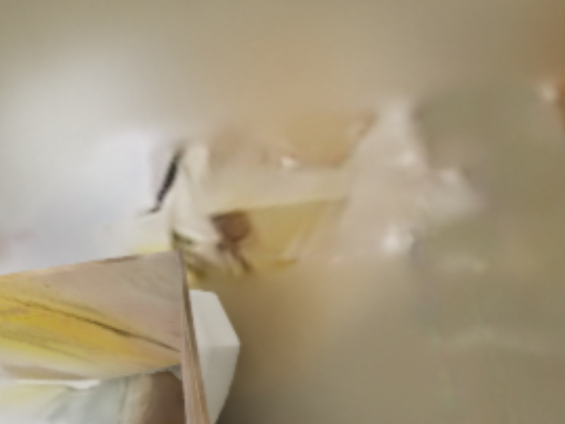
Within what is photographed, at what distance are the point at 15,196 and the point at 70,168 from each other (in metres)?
0.073

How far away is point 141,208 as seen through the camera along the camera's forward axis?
126.3 centimetres

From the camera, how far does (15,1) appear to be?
1368mm

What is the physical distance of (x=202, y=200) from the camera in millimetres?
1274

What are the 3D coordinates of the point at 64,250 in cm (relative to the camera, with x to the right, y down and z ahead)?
(-25.6, 4.5, 123.4)

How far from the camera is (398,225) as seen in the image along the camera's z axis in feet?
4.202

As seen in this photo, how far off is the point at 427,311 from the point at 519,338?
0.360ft

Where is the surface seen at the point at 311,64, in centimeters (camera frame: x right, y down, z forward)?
(3.7, -18.9, 136.4)

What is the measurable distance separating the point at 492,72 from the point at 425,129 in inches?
4.94

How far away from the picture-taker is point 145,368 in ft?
3.460

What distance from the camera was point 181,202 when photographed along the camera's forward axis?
1.271m

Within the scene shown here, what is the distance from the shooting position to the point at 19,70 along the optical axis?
132.7 cm

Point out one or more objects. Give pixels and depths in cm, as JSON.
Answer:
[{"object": "cardboard carton", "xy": [87, 336], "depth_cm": 94.1}]

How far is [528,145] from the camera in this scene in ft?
4.394
